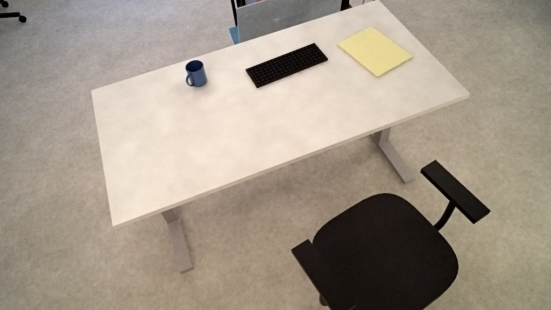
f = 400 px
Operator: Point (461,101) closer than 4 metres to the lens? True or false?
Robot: true
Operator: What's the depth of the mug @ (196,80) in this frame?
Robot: 1.77 metres
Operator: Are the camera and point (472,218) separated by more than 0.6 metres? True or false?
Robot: true
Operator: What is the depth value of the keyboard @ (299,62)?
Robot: 1.82 metres
